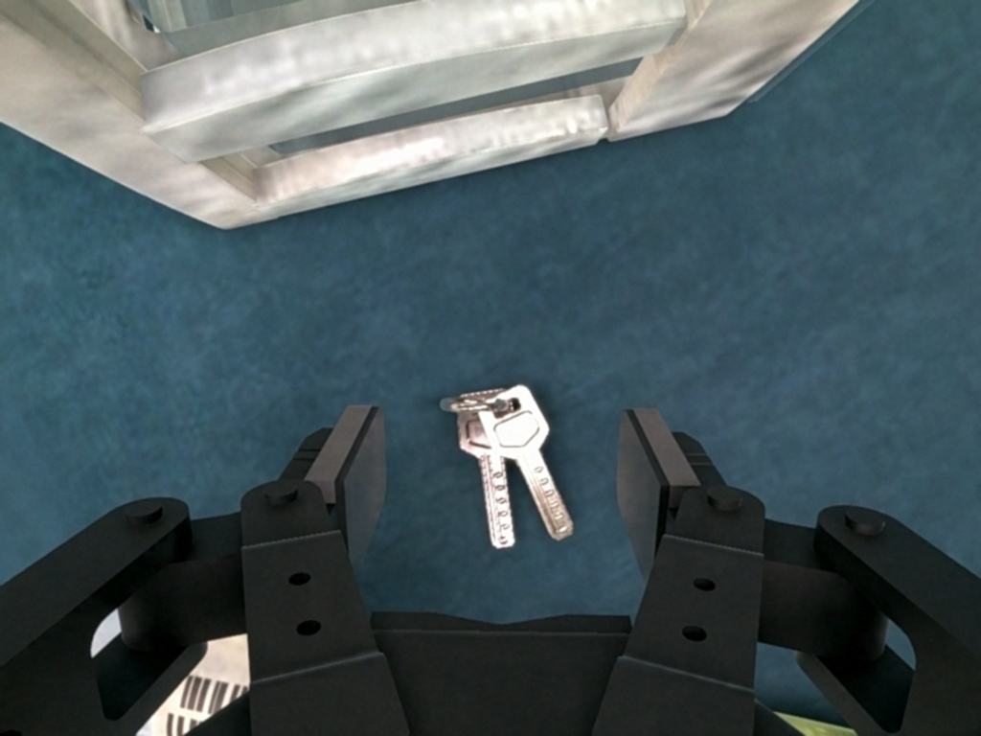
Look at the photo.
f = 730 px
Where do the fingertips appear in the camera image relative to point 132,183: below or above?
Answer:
Below.
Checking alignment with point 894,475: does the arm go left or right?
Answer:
Right.
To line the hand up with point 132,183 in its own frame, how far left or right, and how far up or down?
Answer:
7.3 centimeters left, then 5.5 centimeters up.
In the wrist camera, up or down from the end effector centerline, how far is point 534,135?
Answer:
6.3 centimeters up.
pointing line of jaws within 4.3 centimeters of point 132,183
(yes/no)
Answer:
No.
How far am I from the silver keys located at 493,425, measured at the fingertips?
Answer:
4.6 centimeters.
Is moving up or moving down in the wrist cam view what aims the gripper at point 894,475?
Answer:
Down.
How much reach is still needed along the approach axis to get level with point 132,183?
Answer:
0.7 centimeters.
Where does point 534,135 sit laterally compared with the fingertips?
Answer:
0.8 centimeters right.
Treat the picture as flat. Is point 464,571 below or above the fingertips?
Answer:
Below.
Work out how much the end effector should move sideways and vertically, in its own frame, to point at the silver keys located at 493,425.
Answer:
0.2 centimeters left, then 1.2 centimeters down.
